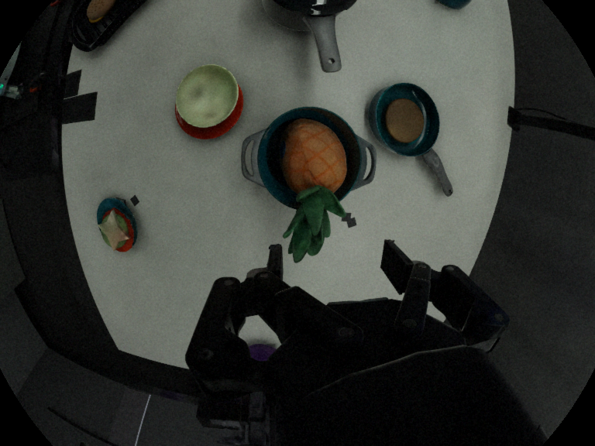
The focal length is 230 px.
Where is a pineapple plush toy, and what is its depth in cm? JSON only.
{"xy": [318, 166], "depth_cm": 22.5}
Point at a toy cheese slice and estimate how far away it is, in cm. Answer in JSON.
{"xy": [116, 230], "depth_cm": 29.4}
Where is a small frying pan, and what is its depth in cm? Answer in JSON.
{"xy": [427, 104], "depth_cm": 28.2}
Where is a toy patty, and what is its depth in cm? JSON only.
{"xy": [400, 117], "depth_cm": 28.3}
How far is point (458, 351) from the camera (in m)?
0.039
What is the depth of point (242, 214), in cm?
33.7
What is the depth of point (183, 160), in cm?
29.8
